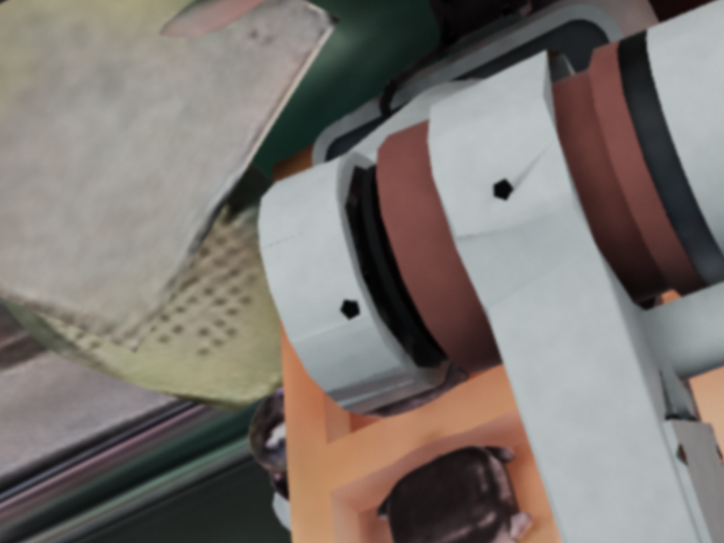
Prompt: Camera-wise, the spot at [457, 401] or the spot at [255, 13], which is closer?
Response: the spot at [457, 401]

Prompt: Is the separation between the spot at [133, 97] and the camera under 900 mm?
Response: yes

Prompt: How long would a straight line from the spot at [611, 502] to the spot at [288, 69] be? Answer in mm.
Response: 457 mm

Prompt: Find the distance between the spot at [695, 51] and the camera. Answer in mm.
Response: 281 mm

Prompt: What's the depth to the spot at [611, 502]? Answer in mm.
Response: 280 mm

